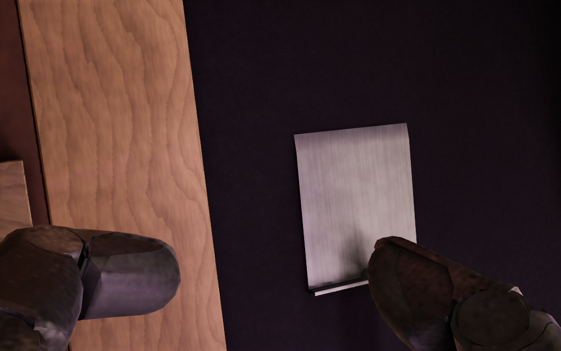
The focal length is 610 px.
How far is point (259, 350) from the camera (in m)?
0.27
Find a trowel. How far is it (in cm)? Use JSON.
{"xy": [371, 167], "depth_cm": 28.8}
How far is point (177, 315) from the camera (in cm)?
21.6
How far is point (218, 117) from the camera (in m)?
0.26
